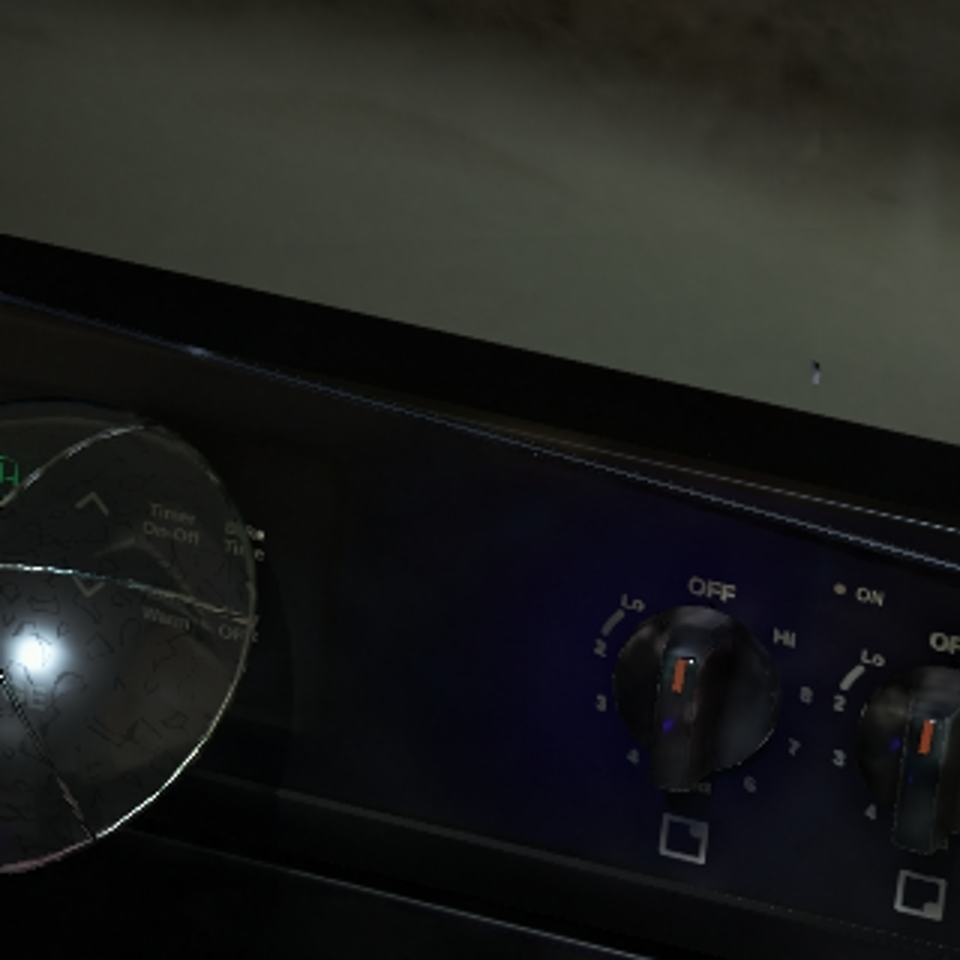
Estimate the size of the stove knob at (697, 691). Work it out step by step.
Real size ≈ 5.0 cm
Opposite edges: (661, 612), (731, 764)
Size in pixels = √((731 − 661)² + (764 − 612)²) = 167 px
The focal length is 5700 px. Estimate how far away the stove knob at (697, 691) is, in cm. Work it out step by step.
Depth = focal length × real size ÷ size in pixels = 5700 × 5.0 ÷ 167 = 170.7 cm
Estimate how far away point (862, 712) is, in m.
1.651
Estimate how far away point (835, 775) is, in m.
1.668
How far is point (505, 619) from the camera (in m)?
1.676
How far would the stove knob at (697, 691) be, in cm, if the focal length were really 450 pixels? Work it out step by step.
Depth = focal length × real size ÷ size in pixels = 450 × 5.0 ÷ 167 = 13.5 cm
